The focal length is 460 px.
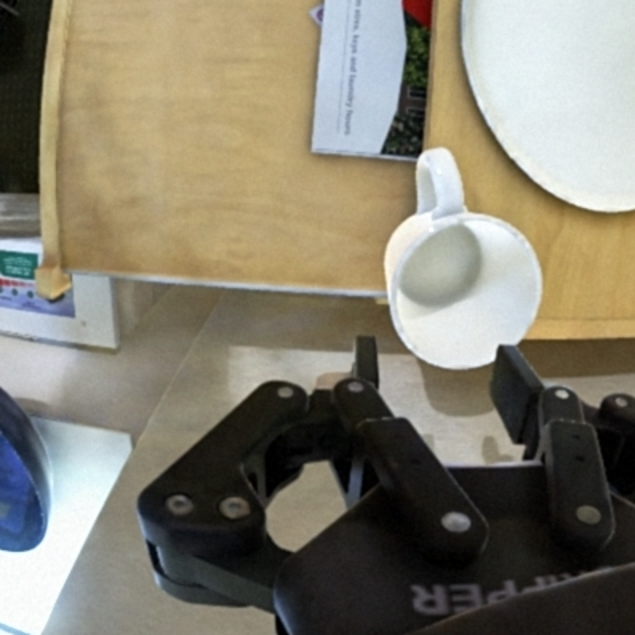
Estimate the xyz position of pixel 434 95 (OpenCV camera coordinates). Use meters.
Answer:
(0.085, -0.160, 0.296)

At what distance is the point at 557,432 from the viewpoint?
0.309ft

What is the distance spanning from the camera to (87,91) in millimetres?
326

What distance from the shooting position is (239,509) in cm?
7.6

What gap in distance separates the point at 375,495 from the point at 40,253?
516 mm

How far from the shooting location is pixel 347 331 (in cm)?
62.9

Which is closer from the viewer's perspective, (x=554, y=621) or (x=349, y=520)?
(x=554, y=621)

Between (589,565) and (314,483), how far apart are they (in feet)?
0.960

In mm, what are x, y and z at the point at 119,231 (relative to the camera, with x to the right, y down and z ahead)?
(-175, -71, 371)

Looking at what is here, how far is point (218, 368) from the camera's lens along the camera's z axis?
19.79 inches

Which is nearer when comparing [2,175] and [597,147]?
[597,147]

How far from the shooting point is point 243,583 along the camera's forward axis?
0.236 ft

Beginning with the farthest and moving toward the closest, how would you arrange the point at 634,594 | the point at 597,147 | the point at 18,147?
the point at 18,147
the point at 597,147
the point at 634,594

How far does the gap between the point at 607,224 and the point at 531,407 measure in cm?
28.8

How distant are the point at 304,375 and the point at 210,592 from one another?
42.6 cm

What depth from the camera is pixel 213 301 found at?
0.713 meters

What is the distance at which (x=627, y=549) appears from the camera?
0.065 m
